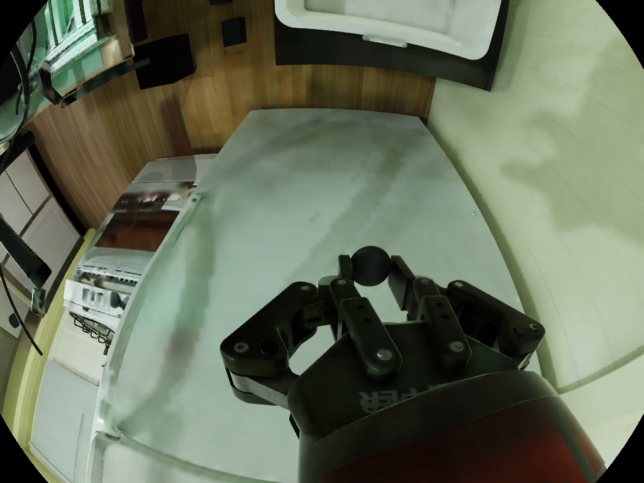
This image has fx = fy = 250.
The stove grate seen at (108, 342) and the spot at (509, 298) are 50.2 in apart.
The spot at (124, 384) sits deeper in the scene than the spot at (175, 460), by 1.7 in.
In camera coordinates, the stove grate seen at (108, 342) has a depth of 27.1 in.
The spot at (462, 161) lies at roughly 27.5 in from the camera.
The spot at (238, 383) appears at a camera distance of 3.0 in.
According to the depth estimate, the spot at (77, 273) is 24.9 in from the camera.
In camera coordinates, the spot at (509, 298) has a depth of 14.5 in.
